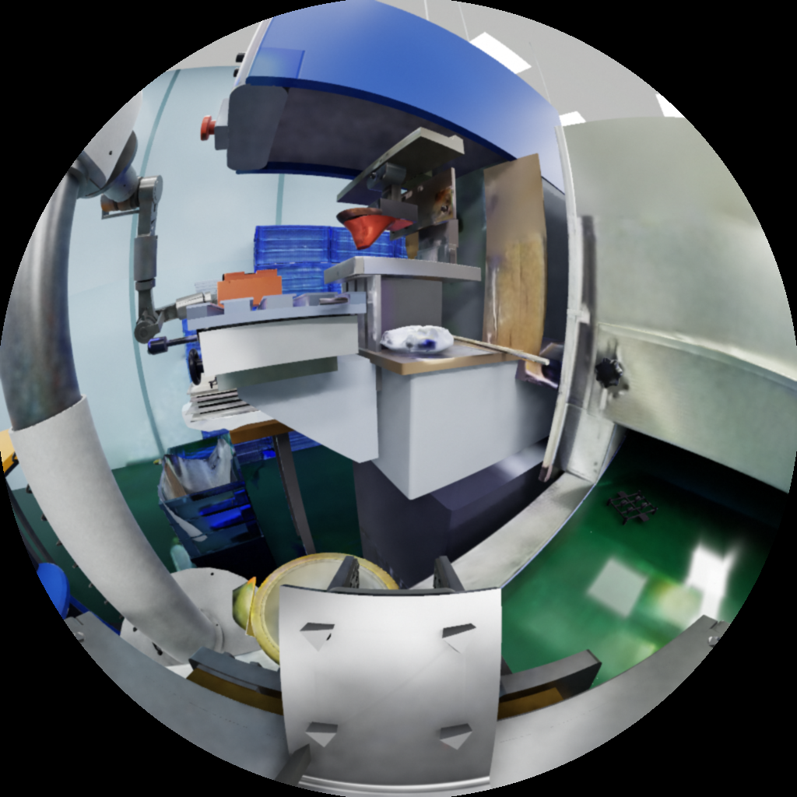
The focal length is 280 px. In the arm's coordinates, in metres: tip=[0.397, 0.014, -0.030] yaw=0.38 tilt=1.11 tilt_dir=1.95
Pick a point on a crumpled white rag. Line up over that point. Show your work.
Crumpled white rag: pixel (424, 335)
Where the gripper would land: (396, 602)
Error right in the image ≈ 0.031 m
Error up in the image ≈ 0.229 m
Image right, in the arm's axes = (cos(yaw), sin(yaw)) = (cos(0.38), sin(0.38)) = (0.929, 0.371)
Image up, in the arm's axes = (-sin(yaw), cos(yaw)) = (-0.371, 0.929)
Move = error right · image right + error up · image up = 0.031 · (0.929, 0.371) + 0.229 · (-0.371, 0.929) = (-0.056, 0.224) m
New position = tip + move = (0.397, 0.014) + (-0.056, 0.224) = (0.341, 0.238) m
Length of the move = √((-0.056)² + 0.224²) = 0.231 m
Already lined up (within 0.02 m)? 0.231 ≥ 0.02, so no
